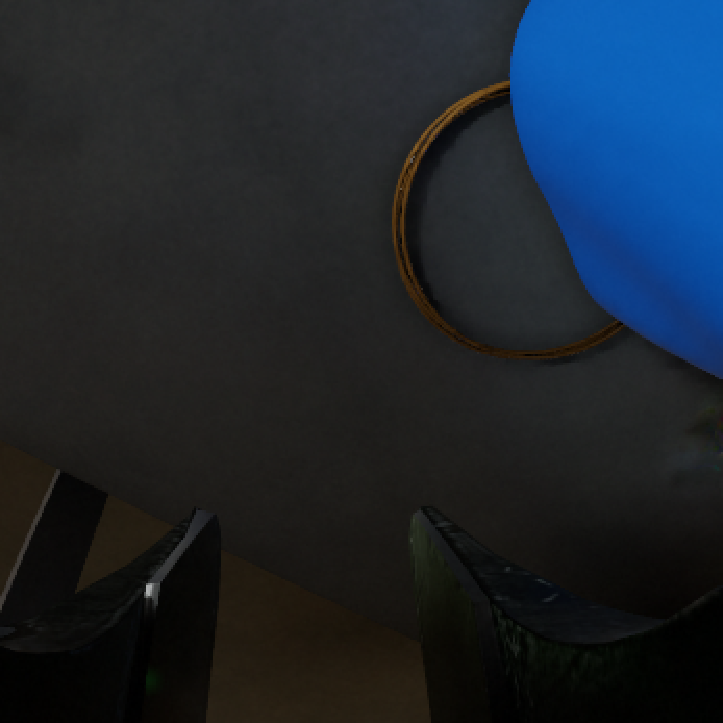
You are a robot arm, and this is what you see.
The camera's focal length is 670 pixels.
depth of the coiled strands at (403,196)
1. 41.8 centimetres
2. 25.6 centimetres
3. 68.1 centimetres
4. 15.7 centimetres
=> 2. 25.6 centimetres
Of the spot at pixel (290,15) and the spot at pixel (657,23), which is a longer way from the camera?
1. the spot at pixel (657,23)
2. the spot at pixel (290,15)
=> 2. the spot at pixel (290,15)
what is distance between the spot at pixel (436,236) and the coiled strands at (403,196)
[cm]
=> 2.3 centimetres
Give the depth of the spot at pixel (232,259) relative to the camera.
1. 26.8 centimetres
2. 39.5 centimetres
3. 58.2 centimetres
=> 1. 26.8 centimetres
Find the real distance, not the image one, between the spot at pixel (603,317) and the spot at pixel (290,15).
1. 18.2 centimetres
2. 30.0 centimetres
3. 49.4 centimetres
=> 1. 18.2 centimetres
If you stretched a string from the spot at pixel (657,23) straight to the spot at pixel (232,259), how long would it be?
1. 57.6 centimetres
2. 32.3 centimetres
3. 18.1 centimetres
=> 3. 18.1 centimetres
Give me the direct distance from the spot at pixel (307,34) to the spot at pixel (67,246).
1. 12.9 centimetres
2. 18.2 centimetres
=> 1. 12.9 centimetres
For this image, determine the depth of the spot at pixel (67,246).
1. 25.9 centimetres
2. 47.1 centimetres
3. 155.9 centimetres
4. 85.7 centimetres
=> 1. 25.9 centimetres
